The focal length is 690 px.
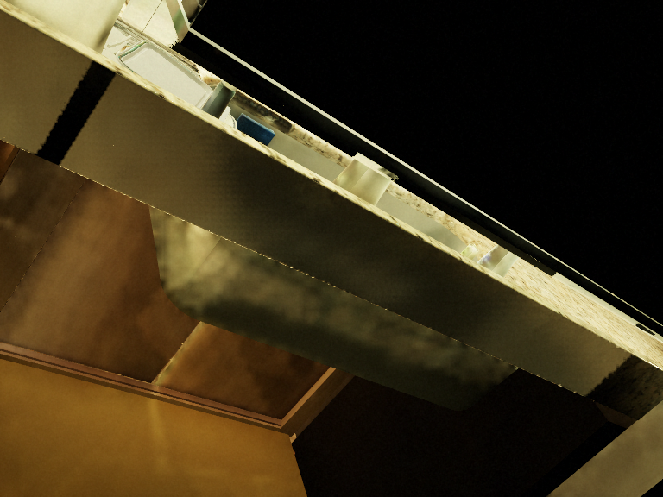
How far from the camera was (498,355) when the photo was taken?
104.7cm

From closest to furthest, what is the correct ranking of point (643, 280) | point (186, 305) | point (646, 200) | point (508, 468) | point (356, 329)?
1. point (646, 200)
2. point (643, 280)
3. point (186, 305)
4. point (356, 329)
5. point (508, 468)

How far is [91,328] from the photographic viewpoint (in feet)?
5.143

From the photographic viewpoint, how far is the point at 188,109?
667 mm

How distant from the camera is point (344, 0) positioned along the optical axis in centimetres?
53.0

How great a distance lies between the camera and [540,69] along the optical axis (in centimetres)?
62.3

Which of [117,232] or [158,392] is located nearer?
[117,232]

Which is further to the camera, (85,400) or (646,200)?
(85,400)

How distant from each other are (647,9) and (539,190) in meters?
0.195

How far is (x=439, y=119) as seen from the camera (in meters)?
0.623

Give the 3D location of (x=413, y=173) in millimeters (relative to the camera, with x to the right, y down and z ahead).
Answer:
(78, -71, 650)

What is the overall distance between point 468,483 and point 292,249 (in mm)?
901

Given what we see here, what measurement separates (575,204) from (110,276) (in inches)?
41.93

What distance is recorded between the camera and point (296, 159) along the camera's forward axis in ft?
4.511

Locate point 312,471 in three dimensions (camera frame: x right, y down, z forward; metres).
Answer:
(-0.050, 0.603, 1.857)

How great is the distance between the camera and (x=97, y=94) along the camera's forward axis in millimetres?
628

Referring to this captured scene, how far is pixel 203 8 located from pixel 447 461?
1.269 m

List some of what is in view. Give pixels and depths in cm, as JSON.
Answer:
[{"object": "blue sponge", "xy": [257, 133], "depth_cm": 128.9}]
